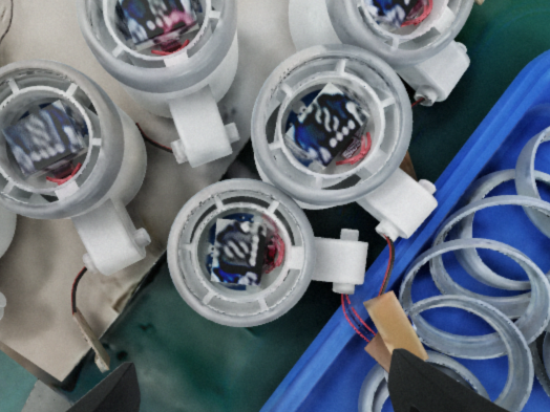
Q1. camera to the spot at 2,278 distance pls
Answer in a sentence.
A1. Its depth is about 18.9 centimetres.

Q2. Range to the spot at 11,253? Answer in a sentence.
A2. The depth is 19.0 centimetres.

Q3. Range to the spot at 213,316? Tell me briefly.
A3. Roughly 15.2 centimetres from the viewpoint.

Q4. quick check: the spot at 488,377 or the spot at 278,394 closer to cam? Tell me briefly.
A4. the spot at 278,394

